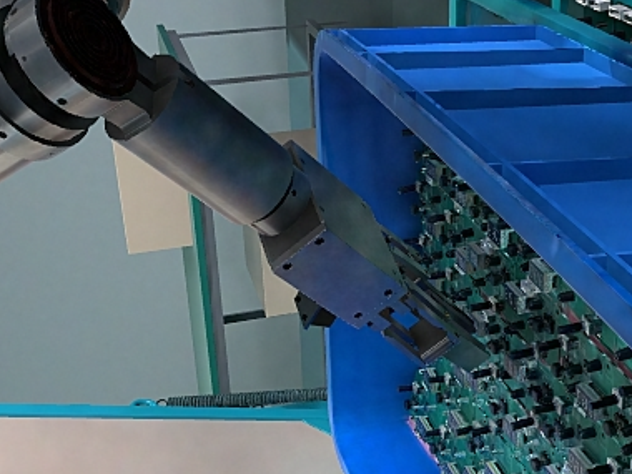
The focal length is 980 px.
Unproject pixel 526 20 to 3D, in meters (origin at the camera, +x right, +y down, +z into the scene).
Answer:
(0.186, -0.190, 0.853)

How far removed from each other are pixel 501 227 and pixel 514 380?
0.402ft

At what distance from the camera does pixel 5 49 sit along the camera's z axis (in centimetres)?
45.3

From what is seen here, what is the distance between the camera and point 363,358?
3.100 ft

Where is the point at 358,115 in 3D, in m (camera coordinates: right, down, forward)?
(0.038, -0.104, 0.845)

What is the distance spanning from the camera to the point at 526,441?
71.7 centimetres

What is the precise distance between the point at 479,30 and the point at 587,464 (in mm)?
384

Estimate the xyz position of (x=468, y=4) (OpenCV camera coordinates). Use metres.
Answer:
(0.160, -0.242, 1.016)

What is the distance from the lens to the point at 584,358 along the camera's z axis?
0.60 metres

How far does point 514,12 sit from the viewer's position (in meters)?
0.88

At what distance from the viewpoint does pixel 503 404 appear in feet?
2.43

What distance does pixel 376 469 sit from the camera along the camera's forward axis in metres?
0.92

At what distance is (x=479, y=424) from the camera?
79.5 cm

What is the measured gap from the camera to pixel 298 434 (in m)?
1.16
